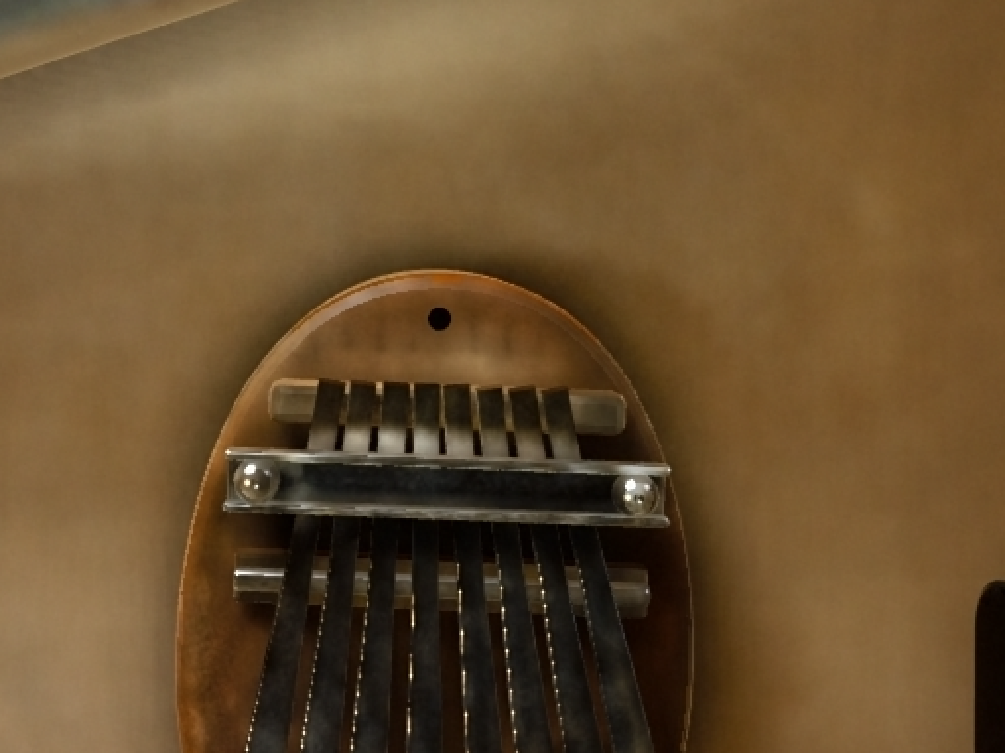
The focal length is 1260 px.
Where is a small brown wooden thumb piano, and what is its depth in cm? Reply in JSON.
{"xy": [458, 576], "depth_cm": 11.9}
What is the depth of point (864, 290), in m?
0.138
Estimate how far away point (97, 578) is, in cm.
14.1
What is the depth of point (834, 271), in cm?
13.8
